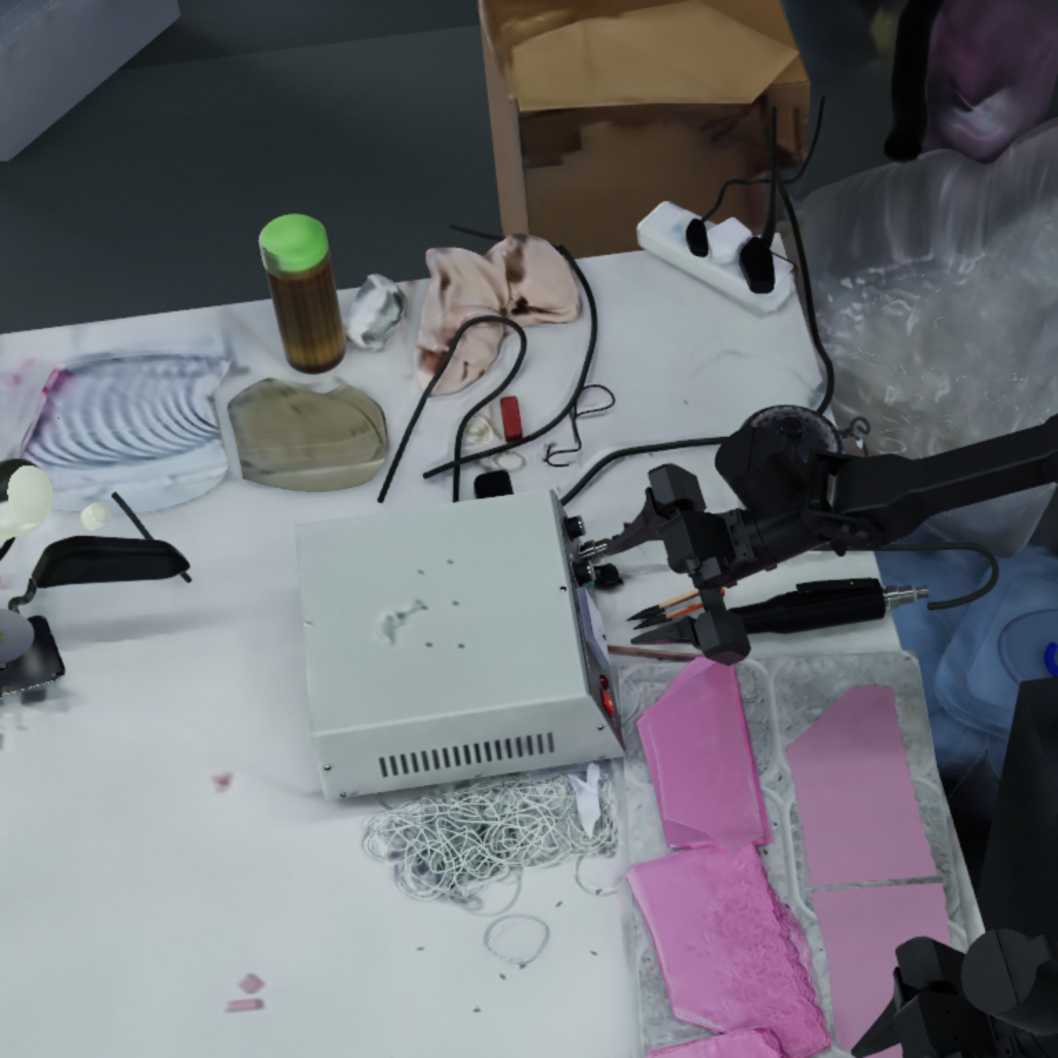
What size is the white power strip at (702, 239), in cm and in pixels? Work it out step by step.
Actual size ≈ 20.1 cm
Edges: (650, 213), (795, 287)
Size in pixels = √((795 − 650)² + (287 − 213)²) = 163 px
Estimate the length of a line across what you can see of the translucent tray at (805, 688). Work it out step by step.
Actual size ≈ 17.9 cm
Edges: (760, 865), (947, 832)
Size in pixels = √((947 − 760)² + (865 − 832)²) = 190 px
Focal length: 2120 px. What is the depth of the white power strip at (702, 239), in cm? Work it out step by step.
Distance = focal length × actual size / size in pixels = 2120 × 20.1 / 163 = 261.4 cm
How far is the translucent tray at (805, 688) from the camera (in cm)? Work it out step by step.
Distance = focal length × actual size / size in pixels = 2120 × 17.9 / 190 = 199.7 cm
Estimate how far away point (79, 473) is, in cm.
234.2
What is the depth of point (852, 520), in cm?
182.6
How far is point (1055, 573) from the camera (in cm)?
277.7
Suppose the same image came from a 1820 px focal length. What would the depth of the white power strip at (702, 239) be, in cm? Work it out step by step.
Distance = focal length × actual size / size in pixels = 1820 × 20.1 / 163 = 224.4 cm
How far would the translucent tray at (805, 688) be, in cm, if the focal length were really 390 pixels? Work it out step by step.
Distance = focal length × actual size / size in pixels = 390 × 17.9 / 190 = 36.7 cm
